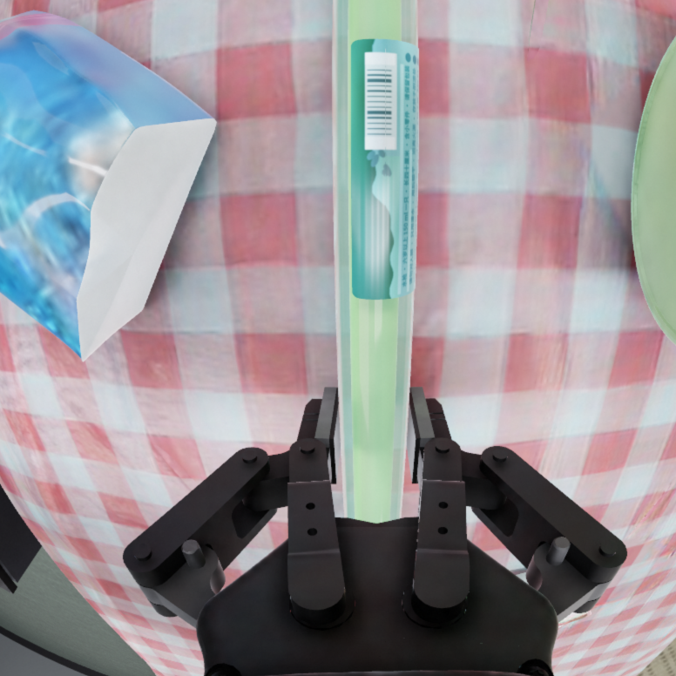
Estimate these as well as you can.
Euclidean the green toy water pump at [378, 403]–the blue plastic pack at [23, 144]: 15 centimetres
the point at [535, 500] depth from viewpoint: 11 centimetres
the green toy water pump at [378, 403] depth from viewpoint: 15 centimetres
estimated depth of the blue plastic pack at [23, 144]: 10 centimetres
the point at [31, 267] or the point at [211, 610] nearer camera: The point at [211, 610]
